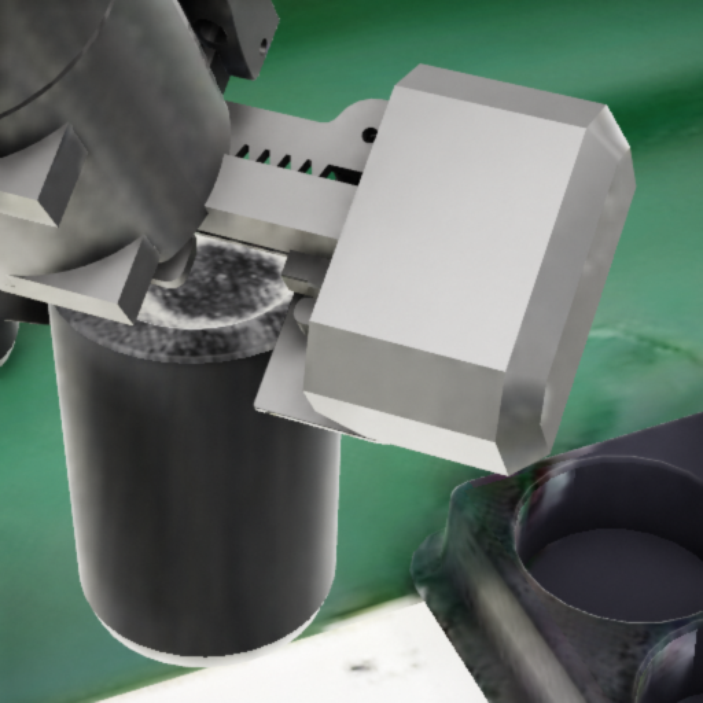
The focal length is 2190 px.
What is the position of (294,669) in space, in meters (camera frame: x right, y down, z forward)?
(-0.016, 0.088, 0.605)

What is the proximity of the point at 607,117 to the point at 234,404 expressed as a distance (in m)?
0.107

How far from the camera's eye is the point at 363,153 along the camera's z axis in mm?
376

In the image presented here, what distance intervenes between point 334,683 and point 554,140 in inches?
10.94

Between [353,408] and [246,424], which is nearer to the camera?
[353,408]

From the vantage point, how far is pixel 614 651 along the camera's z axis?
570mm

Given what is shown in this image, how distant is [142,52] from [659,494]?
0.339 m

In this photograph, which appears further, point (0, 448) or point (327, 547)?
point (0, 448)

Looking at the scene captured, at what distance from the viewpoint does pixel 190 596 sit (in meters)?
0.466

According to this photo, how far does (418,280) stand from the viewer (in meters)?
0.351

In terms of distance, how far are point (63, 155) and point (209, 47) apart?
0.177ft

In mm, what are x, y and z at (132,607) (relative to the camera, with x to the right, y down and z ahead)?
(-47, 55, 474)

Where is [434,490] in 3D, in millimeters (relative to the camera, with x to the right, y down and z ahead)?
(26, 43, 677)

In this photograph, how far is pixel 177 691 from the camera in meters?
0.598

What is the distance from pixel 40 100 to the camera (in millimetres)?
313

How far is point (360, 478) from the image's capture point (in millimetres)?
681

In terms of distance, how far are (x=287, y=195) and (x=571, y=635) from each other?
9.46 inches

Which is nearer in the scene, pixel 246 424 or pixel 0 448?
pixel 246 424

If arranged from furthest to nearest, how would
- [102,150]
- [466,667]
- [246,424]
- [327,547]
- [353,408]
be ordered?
[466,667] > [327,547] > [246,424] > [353,408] > [102,150]

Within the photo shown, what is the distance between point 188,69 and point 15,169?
0.042m

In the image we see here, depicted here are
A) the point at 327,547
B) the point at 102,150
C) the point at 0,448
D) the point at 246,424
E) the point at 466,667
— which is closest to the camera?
the point at 102,150

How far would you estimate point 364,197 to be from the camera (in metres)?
0.358

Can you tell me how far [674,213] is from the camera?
31.15 inches
